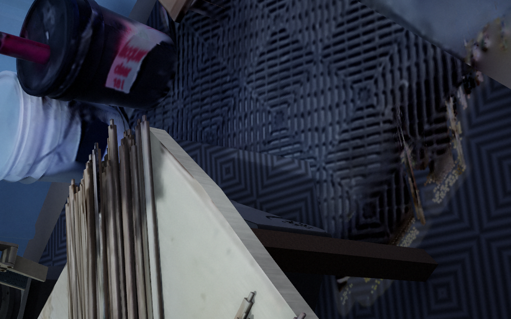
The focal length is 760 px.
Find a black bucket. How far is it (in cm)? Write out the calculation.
Pixel: (106, 71)
Endpoints: (105, 104), (131, 18)
Apparent size = √((131 − 105)² + (104 − 18)²) = 90 px
Real size ≈ 27.4 cm
Distance from the camera = focal length × real size ÷ apparent size = 760 × 27.4 ÷ 90 = 231.4 cm
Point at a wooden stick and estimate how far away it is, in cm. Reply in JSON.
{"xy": [152, 211], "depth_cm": 110.7}
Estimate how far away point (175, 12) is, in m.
2.19
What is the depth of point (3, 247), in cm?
99.8
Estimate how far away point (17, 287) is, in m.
1.06
